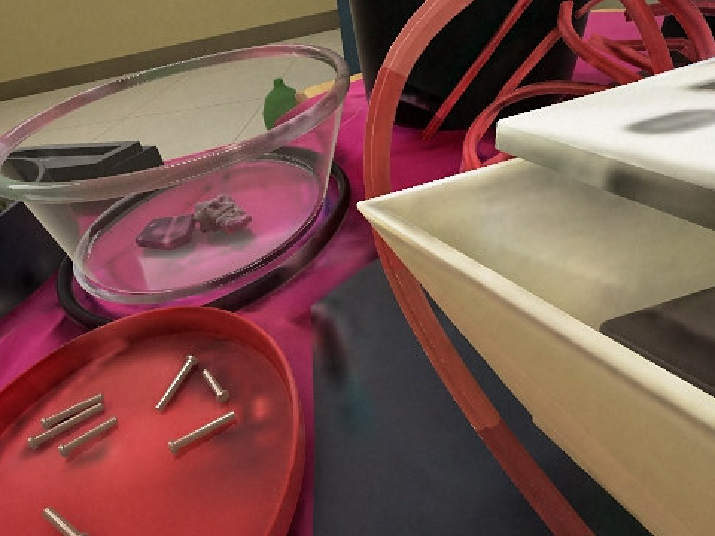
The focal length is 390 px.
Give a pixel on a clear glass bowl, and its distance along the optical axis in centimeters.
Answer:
[192,182], 12.1 centimeters

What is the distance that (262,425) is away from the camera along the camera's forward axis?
11.2 cm

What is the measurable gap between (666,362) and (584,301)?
0.02 metres

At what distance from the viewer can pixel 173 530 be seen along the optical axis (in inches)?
3.67

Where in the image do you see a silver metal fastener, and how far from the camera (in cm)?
(185, 438), 10.8 cm

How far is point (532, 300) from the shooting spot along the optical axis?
42mm

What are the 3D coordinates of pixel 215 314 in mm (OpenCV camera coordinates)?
(-51, 17, 136)

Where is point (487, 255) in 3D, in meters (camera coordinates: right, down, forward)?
(0.022, -0.002, 0.068)

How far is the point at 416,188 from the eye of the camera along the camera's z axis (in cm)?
6.2

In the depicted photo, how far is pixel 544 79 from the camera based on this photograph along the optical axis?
0.24 meters

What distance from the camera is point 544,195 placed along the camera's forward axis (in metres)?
0.07

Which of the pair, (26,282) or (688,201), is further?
(26,282)

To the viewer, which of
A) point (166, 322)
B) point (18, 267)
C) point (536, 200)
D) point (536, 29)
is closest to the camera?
point (536, 200)

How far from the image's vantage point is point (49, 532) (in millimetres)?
96

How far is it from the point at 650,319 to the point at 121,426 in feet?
0.45

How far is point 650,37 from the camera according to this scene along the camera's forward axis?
169 millimetres

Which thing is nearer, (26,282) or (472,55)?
(26,282)

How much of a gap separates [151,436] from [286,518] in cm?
5.2

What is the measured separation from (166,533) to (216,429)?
27mm
